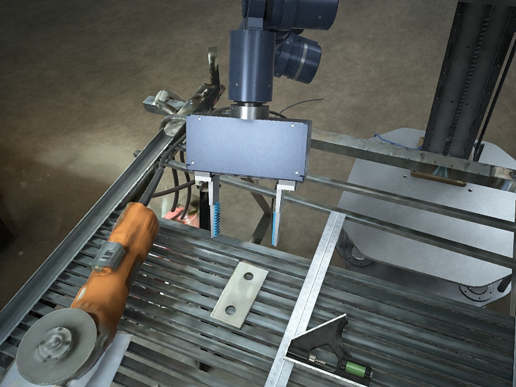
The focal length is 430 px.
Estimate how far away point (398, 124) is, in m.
2.180
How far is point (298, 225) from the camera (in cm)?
180.4
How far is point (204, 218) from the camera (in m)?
1.155
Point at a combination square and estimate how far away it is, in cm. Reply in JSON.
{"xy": [288, 350], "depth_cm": 55.0}
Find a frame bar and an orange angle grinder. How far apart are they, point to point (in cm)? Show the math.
Frame bar: at (205, 93), depth ~ 99.6 cm
Orange angle grinder: at (58, 354), depth ~ 49.8 cm
Gap across the image ~ 43.5 cm
Depth gap = 99.6 - 49.8 = 49.8 cm
Straight-line distance = sqrt(gap across the image**2 + depth gap**2) = sqrt(43.5**2 + 49.8**2) = 66.1 cm
